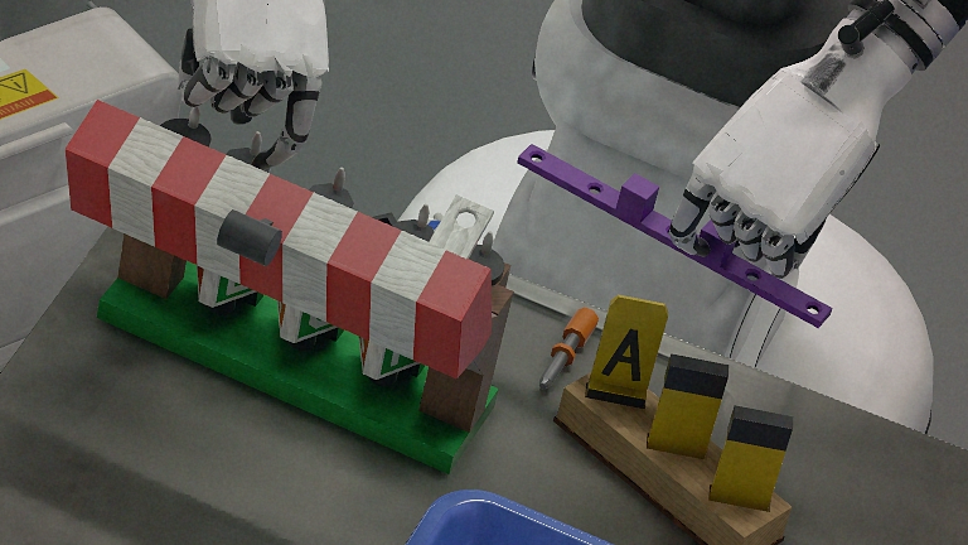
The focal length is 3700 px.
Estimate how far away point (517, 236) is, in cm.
285.2
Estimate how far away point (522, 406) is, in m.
2.31
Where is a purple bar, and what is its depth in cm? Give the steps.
Pixel: (635, 208)
Edges: (531, 143), (832, 309)
Size in the image = sqrt((832 - 531)**2 + (309 - 143)**2) = 344 px
True size ~ 21.3 cm
Distance from the camera = focal length * true size / size in the image = 3700 * 21.3 / 344 = 229.1 cm
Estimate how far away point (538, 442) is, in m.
2.28
